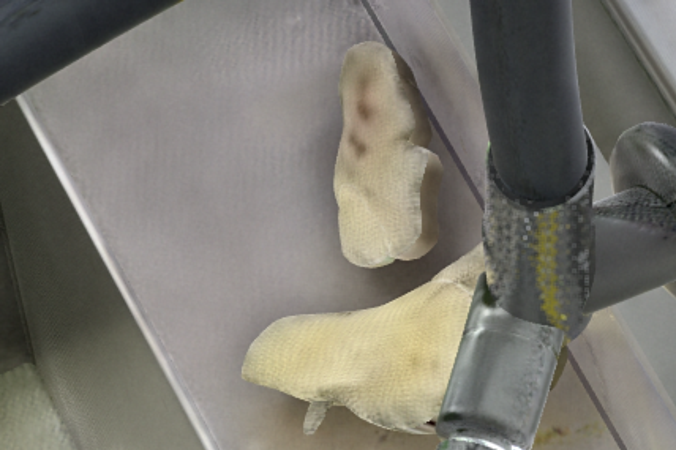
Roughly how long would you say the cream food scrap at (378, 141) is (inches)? ~2.3 inches.
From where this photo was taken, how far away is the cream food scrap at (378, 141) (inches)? ~43.7 inches.
